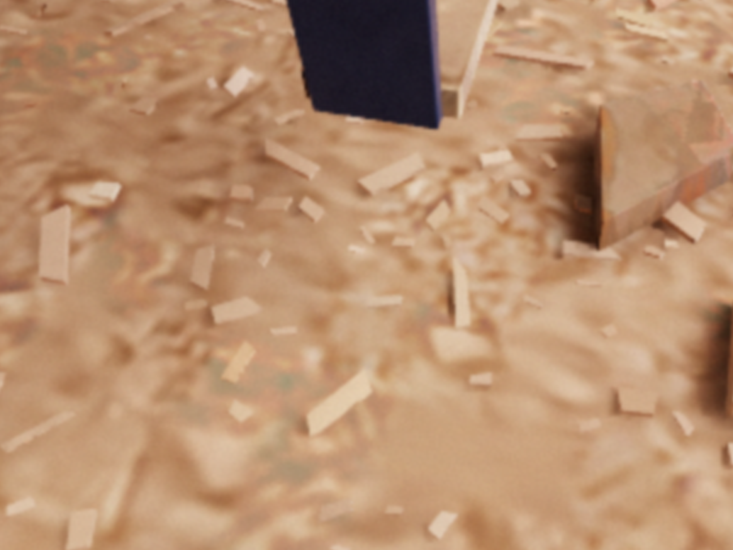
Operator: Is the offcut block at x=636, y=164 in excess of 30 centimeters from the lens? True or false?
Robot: false
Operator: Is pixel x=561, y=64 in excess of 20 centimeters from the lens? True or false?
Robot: true
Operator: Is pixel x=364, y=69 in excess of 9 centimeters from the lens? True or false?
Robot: true
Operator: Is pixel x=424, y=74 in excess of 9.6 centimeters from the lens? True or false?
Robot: true
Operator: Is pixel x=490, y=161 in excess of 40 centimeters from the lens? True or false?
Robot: false
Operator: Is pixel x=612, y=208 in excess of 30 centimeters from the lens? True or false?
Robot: false
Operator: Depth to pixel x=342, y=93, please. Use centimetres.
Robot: 15.8
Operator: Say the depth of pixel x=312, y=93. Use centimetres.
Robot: 16.1
